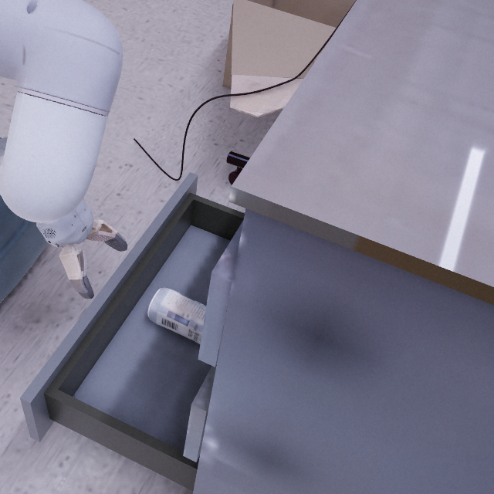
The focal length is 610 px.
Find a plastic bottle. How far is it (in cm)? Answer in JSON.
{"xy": [166, 300], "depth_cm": 111.4}
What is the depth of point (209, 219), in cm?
129.2
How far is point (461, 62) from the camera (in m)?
0.554
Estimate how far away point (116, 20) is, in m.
2.190
